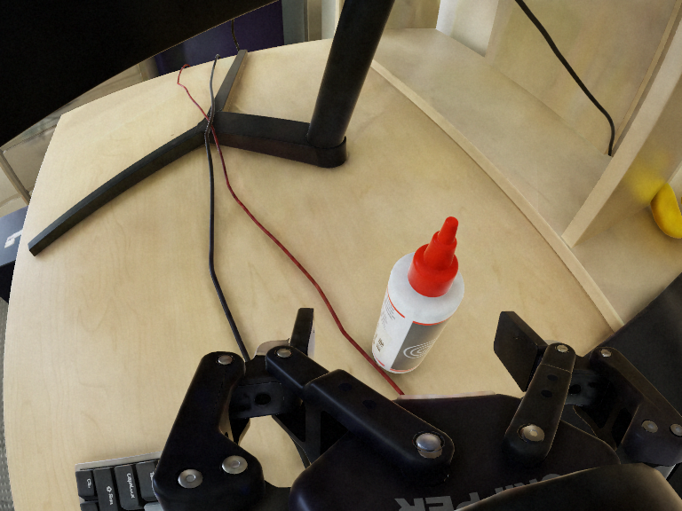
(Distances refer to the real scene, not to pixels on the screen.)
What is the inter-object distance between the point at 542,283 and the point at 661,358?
14.7 centimetres

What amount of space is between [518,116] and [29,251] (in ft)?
2.217

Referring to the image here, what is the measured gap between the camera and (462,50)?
61.2cm

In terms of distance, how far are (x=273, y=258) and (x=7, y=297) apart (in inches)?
40.39

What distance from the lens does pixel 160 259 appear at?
30.9 centimetres

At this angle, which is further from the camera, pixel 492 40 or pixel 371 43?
pixel 492 40

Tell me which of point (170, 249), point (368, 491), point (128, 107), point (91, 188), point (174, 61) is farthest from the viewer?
point (174, 61)

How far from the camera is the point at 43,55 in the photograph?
0.213m

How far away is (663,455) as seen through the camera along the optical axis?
56mm

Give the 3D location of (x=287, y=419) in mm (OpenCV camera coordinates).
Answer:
(-18, 55, 109)

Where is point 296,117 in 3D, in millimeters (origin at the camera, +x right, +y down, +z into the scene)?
(-61, -186, 450)

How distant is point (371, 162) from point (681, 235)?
420mm

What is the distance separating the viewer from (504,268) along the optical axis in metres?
0.312

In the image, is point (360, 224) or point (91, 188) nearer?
point (360, 224)

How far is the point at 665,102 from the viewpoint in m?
0.164

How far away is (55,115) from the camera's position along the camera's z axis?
998 mm

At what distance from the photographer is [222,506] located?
0.056 m
